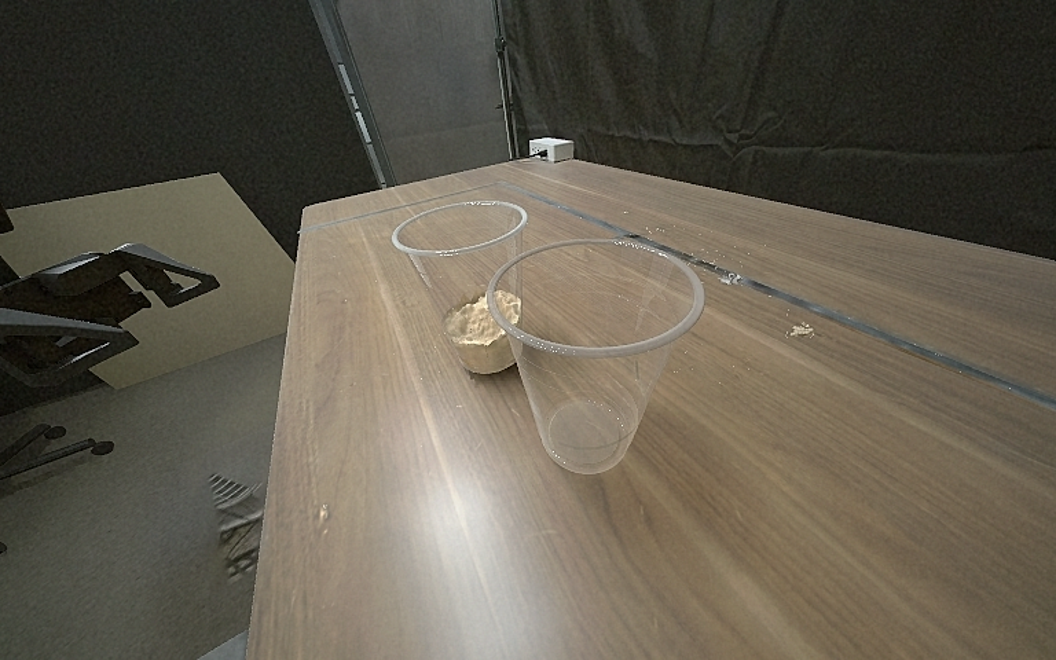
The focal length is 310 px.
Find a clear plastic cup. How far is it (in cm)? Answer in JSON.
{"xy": [554, 308], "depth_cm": 19.3}
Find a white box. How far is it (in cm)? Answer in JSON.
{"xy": [558, 151], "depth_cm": 87.5}
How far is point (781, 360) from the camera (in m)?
0.251
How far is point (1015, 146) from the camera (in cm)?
32.5
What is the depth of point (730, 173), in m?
0.559
